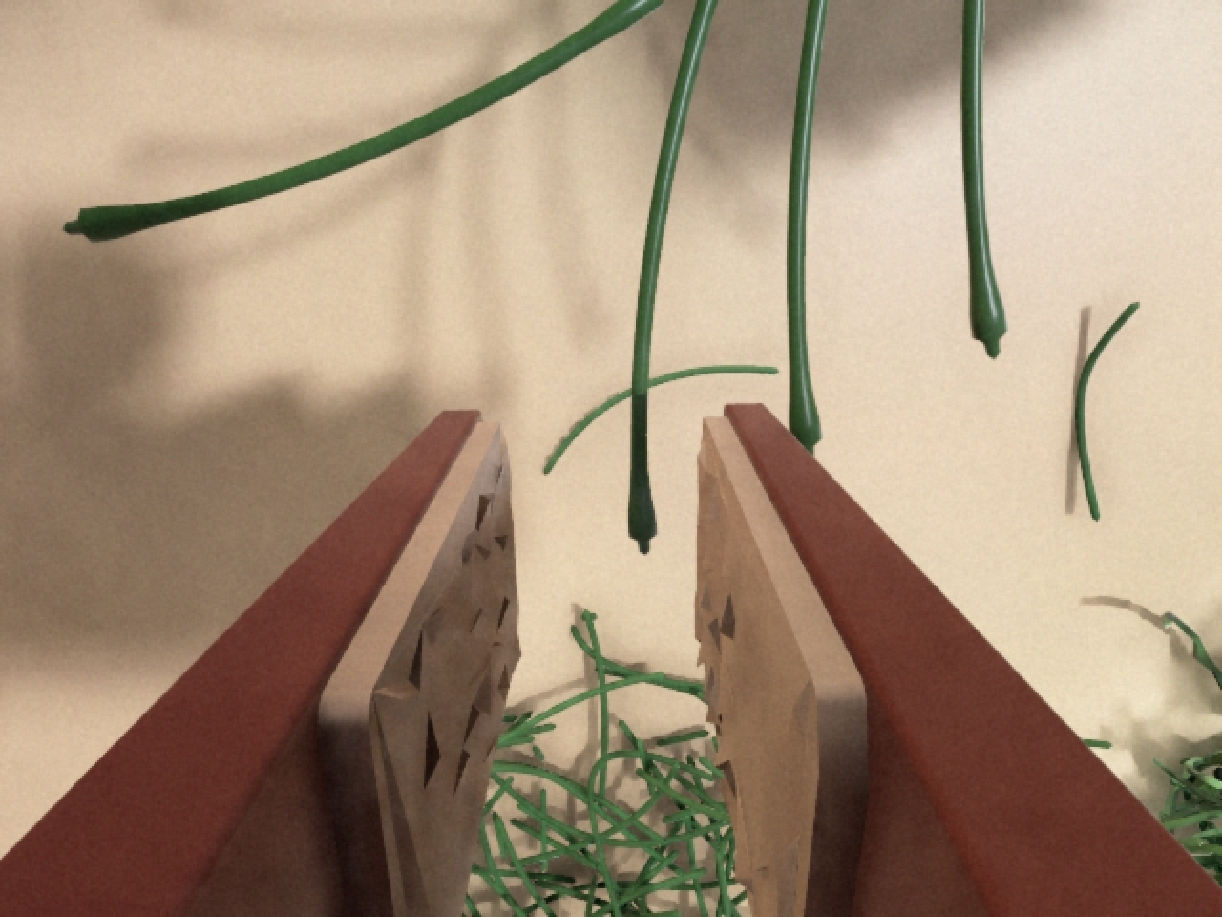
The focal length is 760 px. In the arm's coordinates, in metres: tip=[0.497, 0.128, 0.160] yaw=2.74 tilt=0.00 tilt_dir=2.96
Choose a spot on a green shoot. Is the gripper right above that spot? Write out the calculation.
Green shoot: at (804, 407)
Where the gripper would land: (606, 335)
Error right in the picture ≈ 0.021 m
Error up in the picture ≈ 0.007 m (measured parallel to the ground, though from here the point appears below the landing spot)
Picture right, in the arm's axes = (cos(yaw), sin(yaw)) = (cos(2.74), sin(2.74)) = (-0.920, 0.391)
Picture up, in the arm's axes = (-sin(yaw), cos(yaw)) = (-0.391, -0.920)
Move = error right × picture right + error up × picture up = 0.021 × (-0.920, 0.391) + 0.007 × (-0.391, -0.920) = (-0.022, 0.002) m
New position = tip + move = (0.497, 0.128) + (-0.022, 0.002) = (0.475, 0.130) m
Length of the move = √((-0.022)² + 0.002²) = 0.022 m
Lined up (within 0.02 m)? 0.022 ≥ 0.02, so no
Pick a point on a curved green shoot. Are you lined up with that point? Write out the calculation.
Curved green shoot: at (1114, 329)
Where the gripper would land: (606, 335)
Error right in the picture ≈ 0.105 m
Error up in the picture ≈ 0.000 m
Picture right, in the arm's axes = (cos(yaw), sin(yaw)) = (cos(2.74), sin(2.74)) = (-0.920, 0.391)
Picture up, in the arm's axes = (-sin(yaw), cos(yaw)) = (-0.391, -0.920)
Move = error right × picture right + error up × picture up = 0.105 × (-0.920, 0.391) + 0.000 × (-0.391, -0.920) = (-0.097, 0.041) m
New position = tip + move = (0.497, 0.128) + (-0.097, 0.041) = (0.400, 0.169) m
Length of the move = √((-0.097)² + 0.041²) = 0.105 m
Lined up (within 0.02 m)? 0.105 ≥ 0.02, so no
